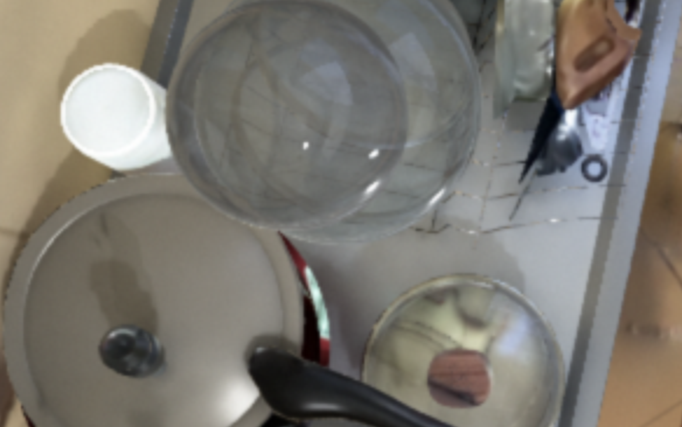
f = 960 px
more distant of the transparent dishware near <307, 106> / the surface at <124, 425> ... The surface at <124, 425>.
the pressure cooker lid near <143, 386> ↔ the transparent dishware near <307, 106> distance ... 28 centimetres.
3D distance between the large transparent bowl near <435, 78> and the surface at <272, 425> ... 32 centimetres.
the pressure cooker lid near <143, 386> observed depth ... 81 centimetres.
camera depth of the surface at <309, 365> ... 79 centimetres.
